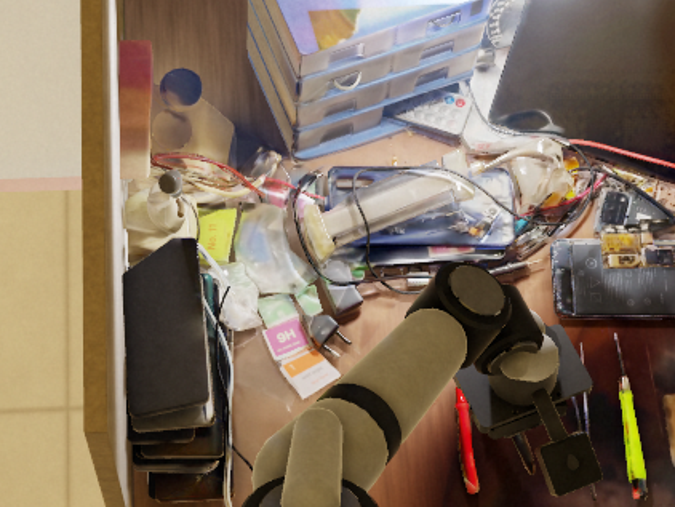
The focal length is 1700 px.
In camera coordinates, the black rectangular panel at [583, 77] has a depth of 1.6 meters.
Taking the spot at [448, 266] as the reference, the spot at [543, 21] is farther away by 0.3 meters.
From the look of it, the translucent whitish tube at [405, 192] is 1.5 meters from the camera.
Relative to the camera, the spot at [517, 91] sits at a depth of 1.6 meters.
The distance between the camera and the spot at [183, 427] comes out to 1.4 meters.
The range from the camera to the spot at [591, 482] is 1.4 meters.
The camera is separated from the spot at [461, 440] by 1.5 meters.
